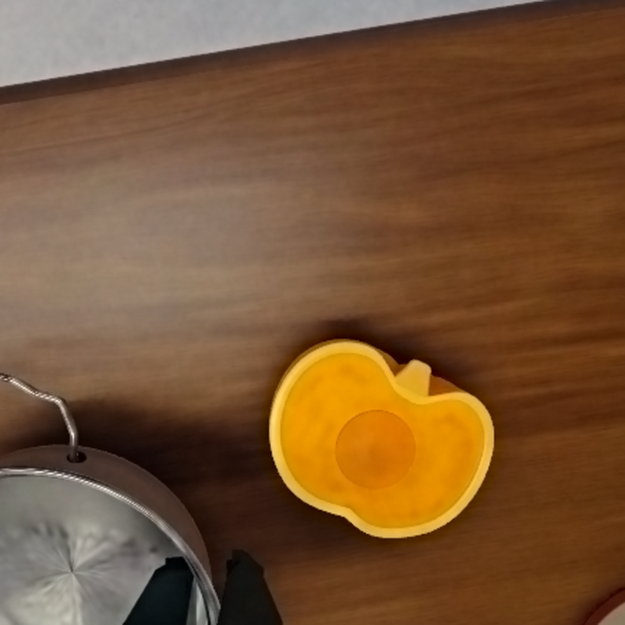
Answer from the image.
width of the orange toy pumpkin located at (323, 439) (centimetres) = 6
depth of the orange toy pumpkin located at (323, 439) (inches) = 5
